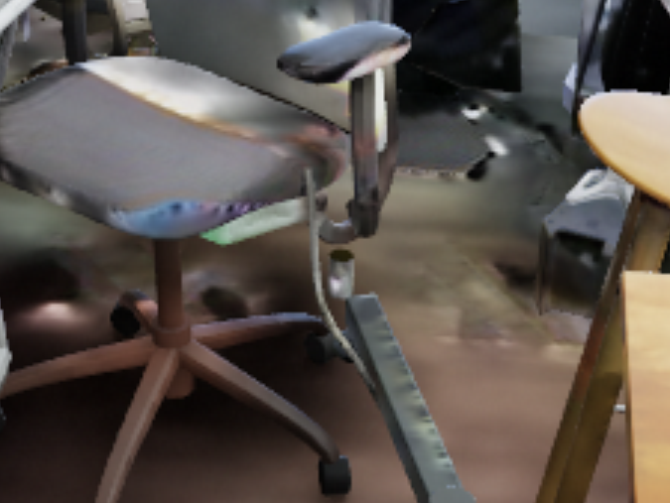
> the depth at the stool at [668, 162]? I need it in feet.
5.7 ft
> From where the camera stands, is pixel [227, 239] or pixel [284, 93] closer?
Pixel [227, 239]
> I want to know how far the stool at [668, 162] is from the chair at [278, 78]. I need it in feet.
3.0 ft
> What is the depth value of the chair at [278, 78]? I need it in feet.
8.2 ft
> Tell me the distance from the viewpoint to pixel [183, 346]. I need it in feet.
8.2 ft
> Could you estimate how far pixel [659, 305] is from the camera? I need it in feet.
5.0 ft
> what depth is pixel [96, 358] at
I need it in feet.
8.3 ft
